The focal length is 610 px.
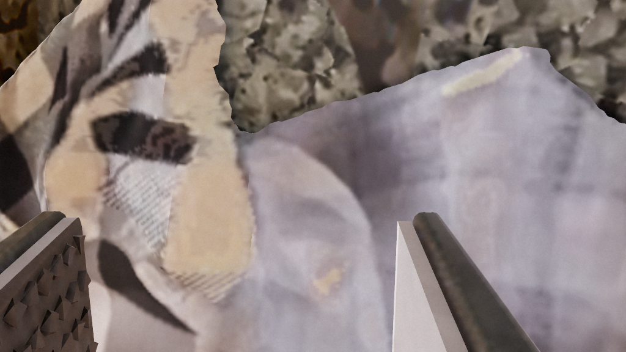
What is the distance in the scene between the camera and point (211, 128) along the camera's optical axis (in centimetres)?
15.8

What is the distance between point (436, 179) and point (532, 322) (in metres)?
0.041

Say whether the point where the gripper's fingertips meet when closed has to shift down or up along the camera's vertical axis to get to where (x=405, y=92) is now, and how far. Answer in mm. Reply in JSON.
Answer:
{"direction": "up", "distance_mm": 38}

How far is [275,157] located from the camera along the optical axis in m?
0.155

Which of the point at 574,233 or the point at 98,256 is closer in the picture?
the point at 574,233

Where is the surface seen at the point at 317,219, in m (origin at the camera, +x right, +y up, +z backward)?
(0.001, -0.011, -0.157)

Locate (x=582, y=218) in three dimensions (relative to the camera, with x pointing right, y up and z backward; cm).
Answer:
(6.1, -1.0, -13.9)

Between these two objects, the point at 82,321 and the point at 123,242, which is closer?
the point at 82,321

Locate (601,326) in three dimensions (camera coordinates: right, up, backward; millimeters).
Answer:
(67, -35, -142)

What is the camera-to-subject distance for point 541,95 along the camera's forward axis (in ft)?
0.456

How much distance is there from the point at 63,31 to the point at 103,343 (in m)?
0.087

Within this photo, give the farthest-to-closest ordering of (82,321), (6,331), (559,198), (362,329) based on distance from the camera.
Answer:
(362,329), (559,198), (82,321), (6,331)

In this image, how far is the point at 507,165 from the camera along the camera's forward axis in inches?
5.61

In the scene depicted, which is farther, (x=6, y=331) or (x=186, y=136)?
(x=186, y=136)

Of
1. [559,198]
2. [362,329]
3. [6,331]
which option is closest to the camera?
[6,331]

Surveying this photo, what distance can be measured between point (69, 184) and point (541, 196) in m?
0.121

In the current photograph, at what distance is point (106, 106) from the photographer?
16.1 cm

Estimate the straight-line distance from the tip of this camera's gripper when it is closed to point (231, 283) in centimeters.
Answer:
7.5

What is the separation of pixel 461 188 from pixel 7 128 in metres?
0.124

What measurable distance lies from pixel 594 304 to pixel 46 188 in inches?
5.49

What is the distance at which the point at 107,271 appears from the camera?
0.170m

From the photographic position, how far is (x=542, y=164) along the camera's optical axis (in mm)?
140

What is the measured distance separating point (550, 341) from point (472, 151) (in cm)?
4.9

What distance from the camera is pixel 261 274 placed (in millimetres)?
167

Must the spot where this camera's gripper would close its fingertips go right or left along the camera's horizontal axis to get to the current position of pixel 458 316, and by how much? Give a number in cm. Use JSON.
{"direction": "right", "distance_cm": 2.6}

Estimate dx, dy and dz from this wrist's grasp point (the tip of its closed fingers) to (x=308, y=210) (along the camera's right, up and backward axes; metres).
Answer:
(0.010, 0.009, -0.063)

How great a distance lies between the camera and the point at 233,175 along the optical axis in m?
0.162
